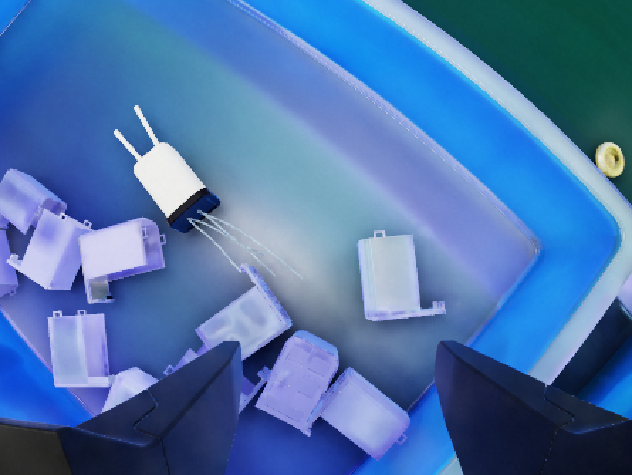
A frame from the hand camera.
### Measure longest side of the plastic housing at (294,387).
4 cm.

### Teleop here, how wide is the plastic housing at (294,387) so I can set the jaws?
3 cm.

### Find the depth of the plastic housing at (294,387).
20 cm.

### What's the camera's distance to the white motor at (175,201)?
22 cm.

